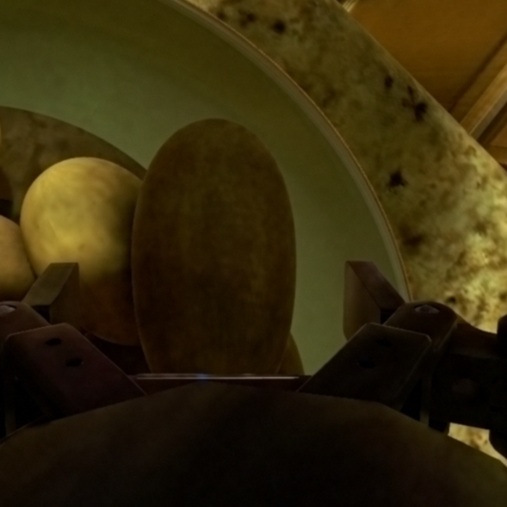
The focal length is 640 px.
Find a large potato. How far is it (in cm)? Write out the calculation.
Position in the image: (219, 277)
Edge pixels: (131, 246), (295, 246)
Span in the image = 295 - 131 = 164 px
Physical span ≈ 4.8 cm
Depth = focal length × physical span / span in the image = 640 × 4.8 / 164 = 18.7 cm
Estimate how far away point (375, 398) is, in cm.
8.8
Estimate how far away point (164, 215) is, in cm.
17.8
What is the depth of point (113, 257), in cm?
20.8
